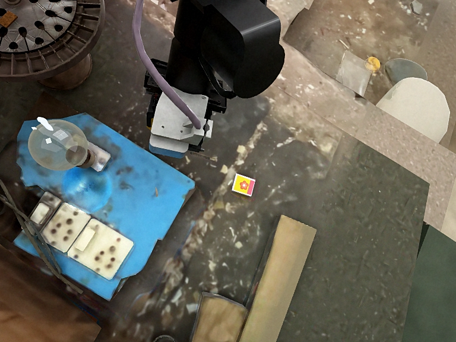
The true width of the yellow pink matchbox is 1.3 inches.
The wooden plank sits 16.2 inches from the camera.
